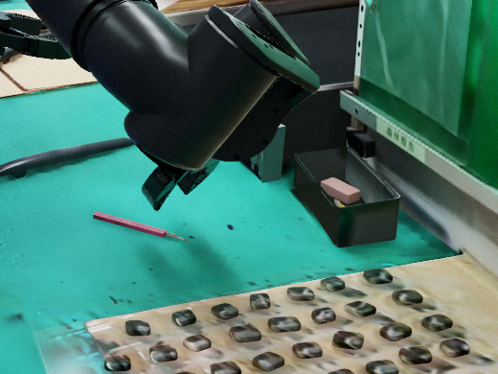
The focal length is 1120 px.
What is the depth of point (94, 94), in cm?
193.1
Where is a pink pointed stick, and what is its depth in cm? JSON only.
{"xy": [157, 230], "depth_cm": 147.5}
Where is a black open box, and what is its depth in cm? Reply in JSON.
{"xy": [359, 217], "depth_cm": 143.3}
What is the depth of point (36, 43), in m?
1.621
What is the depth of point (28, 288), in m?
1.356
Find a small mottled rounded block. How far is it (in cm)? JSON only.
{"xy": [203, 343], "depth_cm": 122.7}
